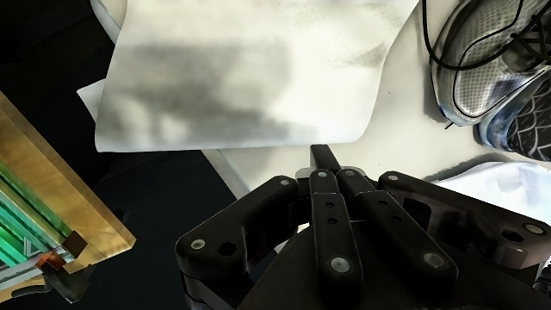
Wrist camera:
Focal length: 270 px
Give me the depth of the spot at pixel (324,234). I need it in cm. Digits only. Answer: 8.2
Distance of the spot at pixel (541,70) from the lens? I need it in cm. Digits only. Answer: 27.6
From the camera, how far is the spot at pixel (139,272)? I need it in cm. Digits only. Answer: 160.6
